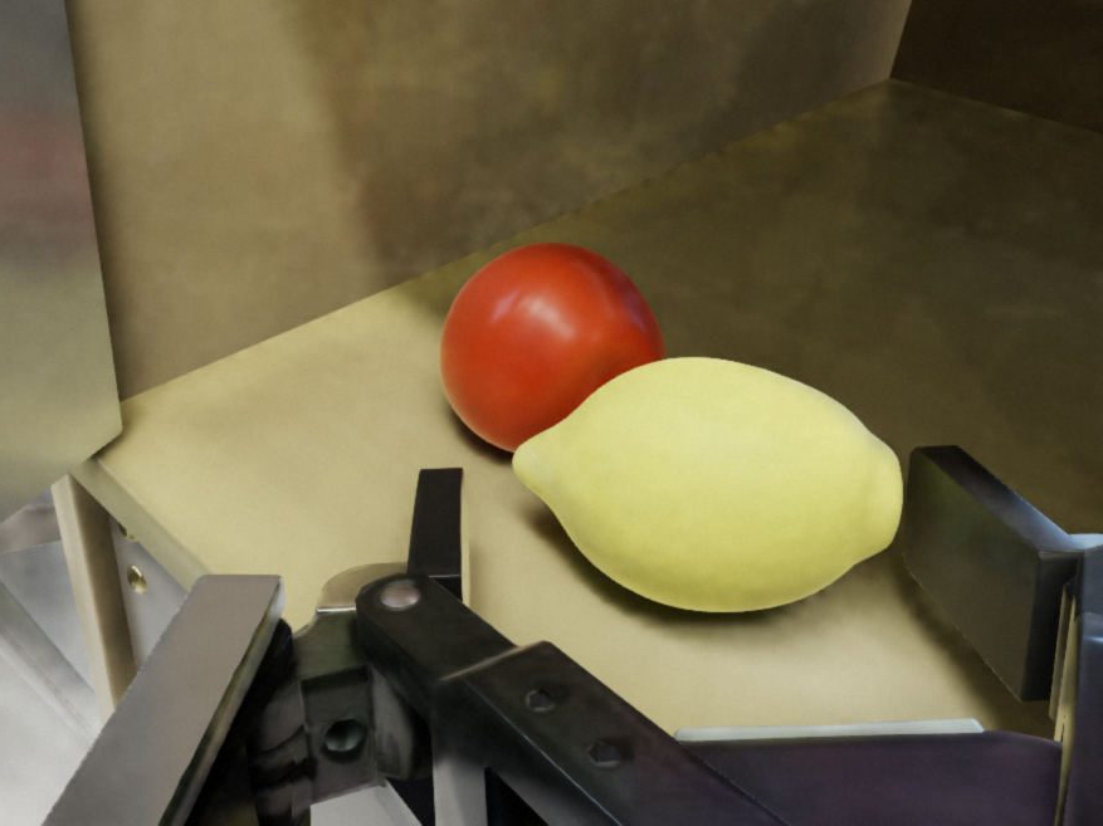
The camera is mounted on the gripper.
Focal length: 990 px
**Question:** How wide should I open the fingers to get around the yellow lemon? Report lengths in metres. Tell me briefly.
**Answer:** Width-wise, the yellow lemon comes in at 0.044m.

**Question:** How far into the scene is the yellow lemon, counting from the camera? Report lengths in metres. Tell me briefly.
**Answer:** From the viewpoint of this photo, the yellow lemon is 0.140m away.

